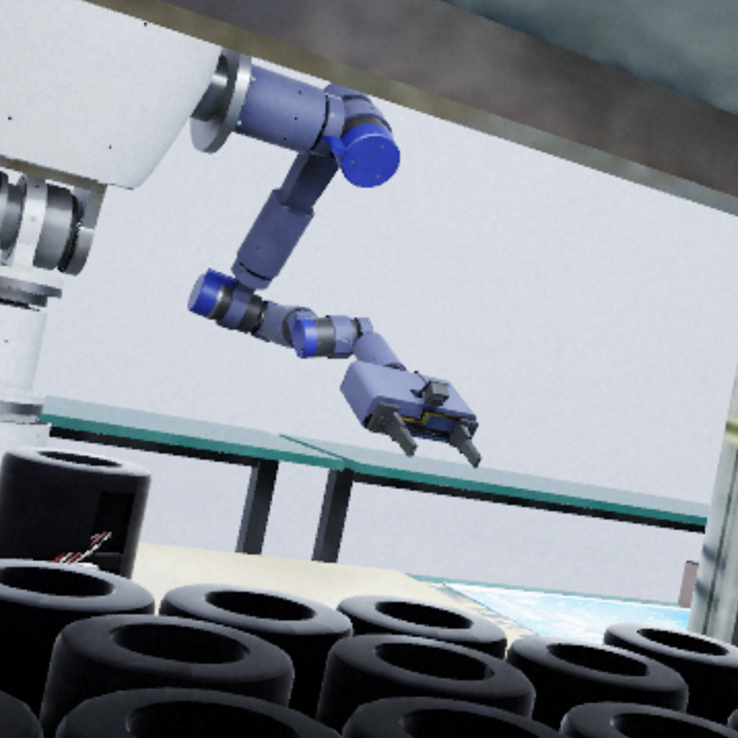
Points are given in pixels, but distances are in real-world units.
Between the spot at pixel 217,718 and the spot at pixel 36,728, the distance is 6 cm.
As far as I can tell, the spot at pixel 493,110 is 56 cm from the camera.
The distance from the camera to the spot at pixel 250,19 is 51 cm.
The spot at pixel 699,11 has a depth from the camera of 48 cm.
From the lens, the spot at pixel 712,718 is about 56 cm away.
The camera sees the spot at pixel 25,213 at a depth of 136 cm.
